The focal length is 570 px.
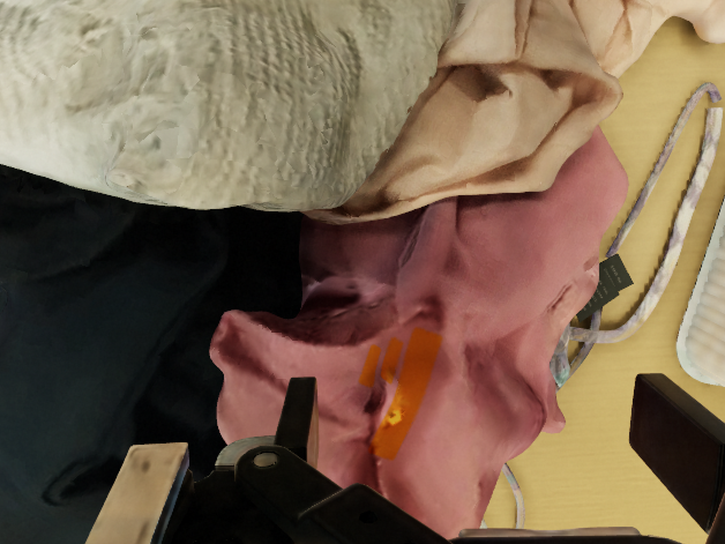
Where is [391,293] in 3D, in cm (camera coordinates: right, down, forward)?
(1.2, 0.9, 22.6)

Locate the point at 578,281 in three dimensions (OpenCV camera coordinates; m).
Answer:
(0.100, 0.004, 0.264)

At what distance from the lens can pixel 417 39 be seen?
20.8 centimetres

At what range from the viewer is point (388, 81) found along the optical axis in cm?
20.3

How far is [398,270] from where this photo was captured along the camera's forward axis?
0.231 metres

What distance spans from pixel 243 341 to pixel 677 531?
0.308 metres

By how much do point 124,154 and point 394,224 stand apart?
11.5cm

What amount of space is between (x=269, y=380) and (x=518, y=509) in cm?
21.1

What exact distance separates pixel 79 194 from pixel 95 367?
65 mm

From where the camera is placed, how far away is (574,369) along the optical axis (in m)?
0.319

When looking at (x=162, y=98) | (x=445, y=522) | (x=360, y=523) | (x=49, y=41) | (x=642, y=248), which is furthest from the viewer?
(x=642, y=248)

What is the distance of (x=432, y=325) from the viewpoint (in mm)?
224

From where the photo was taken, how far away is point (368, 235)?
24.5 cm

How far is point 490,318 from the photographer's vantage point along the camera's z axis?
9.21 inches

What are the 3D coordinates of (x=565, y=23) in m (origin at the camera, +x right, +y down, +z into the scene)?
(0.078, -0.096, 0.222)

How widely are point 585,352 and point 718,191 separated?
110 millimetres

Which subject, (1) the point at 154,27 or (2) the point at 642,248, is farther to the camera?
(2) the point at 642,248

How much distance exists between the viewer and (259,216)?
249 mm

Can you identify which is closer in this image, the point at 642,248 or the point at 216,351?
the point at 216,351

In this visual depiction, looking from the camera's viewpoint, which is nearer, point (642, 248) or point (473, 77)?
point (473, 77)

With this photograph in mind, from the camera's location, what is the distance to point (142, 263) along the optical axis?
0.712 feet

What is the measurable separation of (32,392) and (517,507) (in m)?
0.267

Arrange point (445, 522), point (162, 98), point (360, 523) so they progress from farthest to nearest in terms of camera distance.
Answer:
point (445, 522) → point (162, 98) → point (360, 523)
